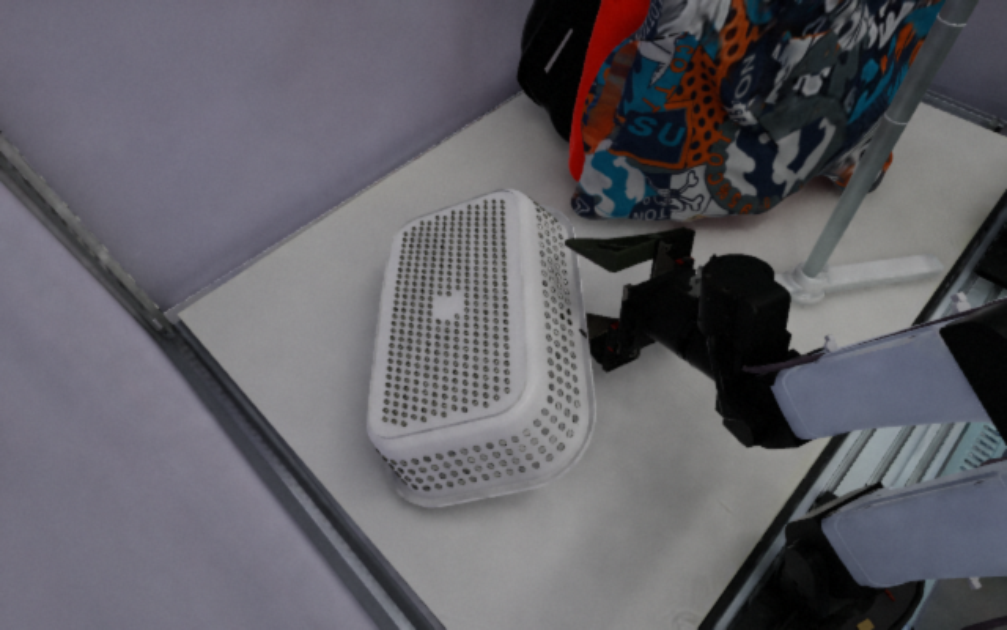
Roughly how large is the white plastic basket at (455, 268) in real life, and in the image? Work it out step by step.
Actual span ≈ 34.5 cm
Edges: (456, 203), (491, 497)
Apparent span = √((491 − 456)² + (497 − 203)²) = 296 px
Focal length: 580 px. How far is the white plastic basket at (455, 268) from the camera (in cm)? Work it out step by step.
Distance = focal length × actual span ÷ apparent span = 580 × 34.5 ÷ 296 = 67.6 cm
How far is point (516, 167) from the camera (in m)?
0.927
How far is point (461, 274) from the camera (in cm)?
64.6
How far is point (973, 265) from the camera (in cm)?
78.3
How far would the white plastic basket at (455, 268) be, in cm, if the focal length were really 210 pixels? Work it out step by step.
Distance = focal length × actual span ÷ apparent span = 210 × 34.5 ÷ 296 = 24.5 cm
